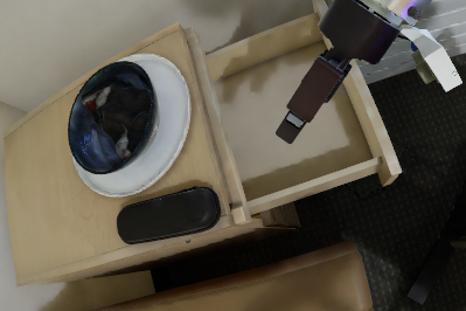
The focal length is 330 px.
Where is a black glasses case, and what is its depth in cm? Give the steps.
Position in the image: (155, 223)
Edge pixels: (162, 195), (174, 237)
Span in pixels = √((174 − 162)² + (237 − 195)²) = 44 px
Real span ≈ 6.4 cm
Depth = focal length × real span / span in pixels = 330 × 6.4 / 44 = 48.0 cm
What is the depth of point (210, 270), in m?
1.255
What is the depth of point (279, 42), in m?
0.655
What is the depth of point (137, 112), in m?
0.515
